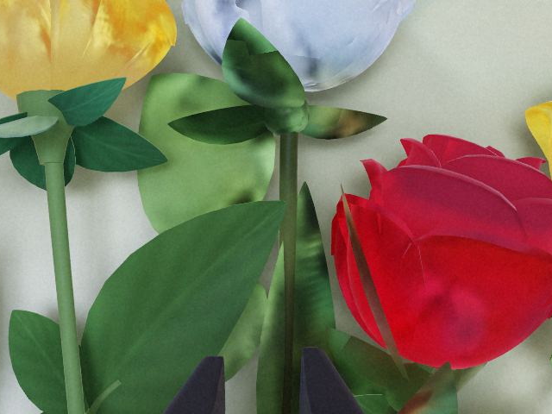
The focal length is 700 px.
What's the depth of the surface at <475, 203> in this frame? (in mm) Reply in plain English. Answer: From the viewpoint of this photo, the surface at <475, 203> is 142 millimeters away.
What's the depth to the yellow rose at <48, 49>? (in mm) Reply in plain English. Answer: The z-distance from the camera to the yellow rose at <48, 49> is 135 millimeters.
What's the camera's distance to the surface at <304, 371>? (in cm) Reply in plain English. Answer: Measured from the camera, the surface at <304, 371> is 10 centimeters away.
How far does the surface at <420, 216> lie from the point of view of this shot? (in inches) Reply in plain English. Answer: The surface at <420, 216> appears at a camera distance of 6 inches.
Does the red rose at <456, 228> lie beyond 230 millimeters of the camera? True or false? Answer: False
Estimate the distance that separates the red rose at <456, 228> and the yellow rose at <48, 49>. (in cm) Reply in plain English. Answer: A straight line from the red rose at <456, 228> to the yellow rose at <48, 49> would be 9 centimeters long.
